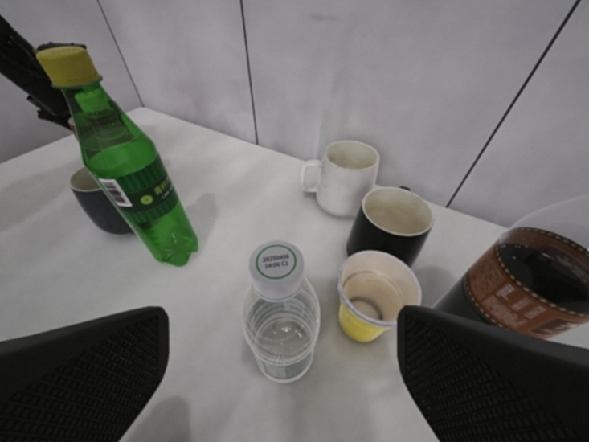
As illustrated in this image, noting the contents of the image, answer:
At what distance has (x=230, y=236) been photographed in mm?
373

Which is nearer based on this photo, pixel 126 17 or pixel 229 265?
pixel 229 265

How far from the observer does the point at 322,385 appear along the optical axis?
0.243 m

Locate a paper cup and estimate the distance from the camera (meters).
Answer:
[377, 278], 0.265 meters

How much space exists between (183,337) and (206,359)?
39mm

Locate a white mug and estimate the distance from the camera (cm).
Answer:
[340, 173], 34.5 cm

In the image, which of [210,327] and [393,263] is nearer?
[393,263]

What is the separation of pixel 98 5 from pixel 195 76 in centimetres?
27.6

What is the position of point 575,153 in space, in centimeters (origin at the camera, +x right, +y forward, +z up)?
(33.6, 29.1, 8.1)

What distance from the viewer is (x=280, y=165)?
0.500 m

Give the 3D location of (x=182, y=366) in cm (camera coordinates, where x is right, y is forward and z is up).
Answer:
(-11.7, 25.4, -15.3)

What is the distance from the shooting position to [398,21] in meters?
0.300

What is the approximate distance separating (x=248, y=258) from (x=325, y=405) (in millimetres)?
193

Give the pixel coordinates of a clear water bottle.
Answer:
[287, 320]

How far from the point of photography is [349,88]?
14.92 inches

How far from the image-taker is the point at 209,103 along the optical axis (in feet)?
1.818

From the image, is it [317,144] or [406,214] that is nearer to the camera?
[406,214]

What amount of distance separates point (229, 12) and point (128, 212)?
372 millimetres

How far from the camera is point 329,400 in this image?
0.770 ft

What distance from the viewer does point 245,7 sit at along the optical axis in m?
0.383

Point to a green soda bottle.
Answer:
[109, 158]
